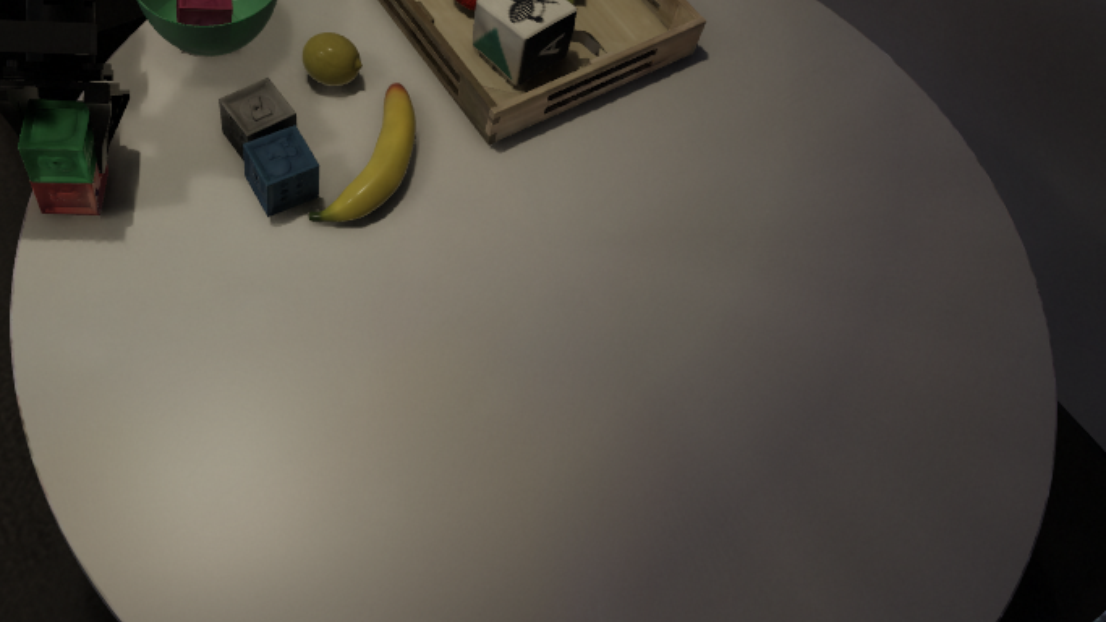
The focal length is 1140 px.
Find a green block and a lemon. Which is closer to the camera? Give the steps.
Green block: pixel (67, 130), depth ≈ 99.3 cm
Lemon: pixel (324, 62), depth ≈ 115.7 cm
Compare the depths: 99.3 < 115.7
Answer: green block
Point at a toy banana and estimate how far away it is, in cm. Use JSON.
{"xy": [387, 178], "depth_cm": 109.5}
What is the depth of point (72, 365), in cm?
98.0
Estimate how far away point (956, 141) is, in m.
1.261
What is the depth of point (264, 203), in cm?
109.3
